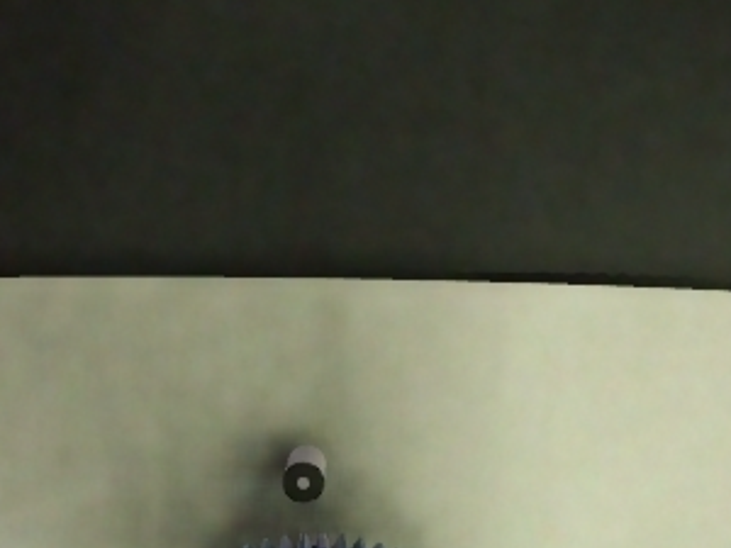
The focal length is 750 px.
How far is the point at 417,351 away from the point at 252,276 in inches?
1.51

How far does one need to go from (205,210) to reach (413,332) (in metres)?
0.051

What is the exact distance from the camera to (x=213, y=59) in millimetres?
160

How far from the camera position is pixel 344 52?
16.2cm

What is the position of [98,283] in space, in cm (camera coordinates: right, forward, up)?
(-5.5, 15.0, -0.1)

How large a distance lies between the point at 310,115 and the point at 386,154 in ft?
0.060

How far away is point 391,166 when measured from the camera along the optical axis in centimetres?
16.1

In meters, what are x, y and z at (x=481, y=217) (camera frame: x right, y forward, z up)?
(0.025, 0.161, 0.012)

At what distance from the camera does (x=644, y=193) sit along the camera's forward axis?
0.163 meters

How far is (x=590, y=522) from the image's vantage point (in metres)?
0.152

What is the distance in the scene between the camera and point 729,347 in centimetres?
15.6

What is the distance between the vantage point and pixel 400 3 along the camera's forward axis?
0.535 ft

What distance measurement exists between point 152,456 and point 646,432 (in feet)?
0.348

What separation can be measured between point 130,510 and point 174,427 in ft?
0.068

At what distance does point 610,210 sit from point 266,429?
0.089 metres

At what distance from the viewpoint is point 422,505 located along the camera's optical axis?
15.0 centimetres

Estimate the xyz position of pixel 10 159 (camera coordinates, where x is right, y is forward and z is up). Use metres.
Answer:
(-0.080, 0.157, 0.027)

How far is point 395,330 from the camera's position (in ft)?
0.499
